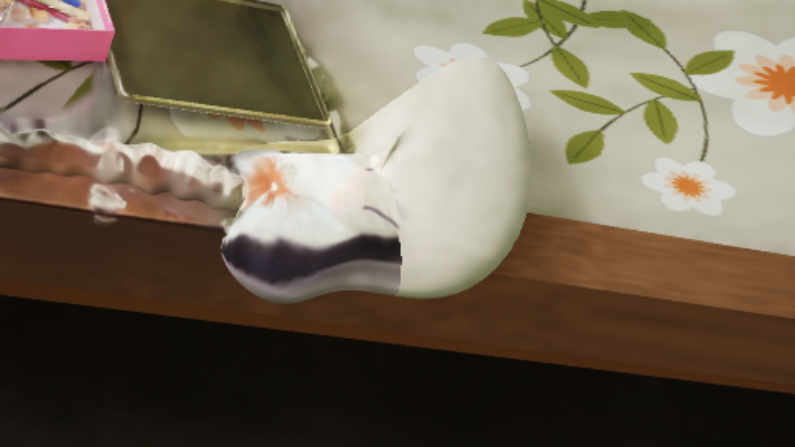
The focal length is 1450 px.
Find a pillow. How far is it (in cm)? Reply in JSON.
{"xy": [460, 200], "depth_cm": 135.2}
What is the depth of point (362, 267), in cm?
131.9
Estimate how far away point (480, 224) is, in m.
1.348
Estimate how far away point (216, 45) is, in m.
1.424
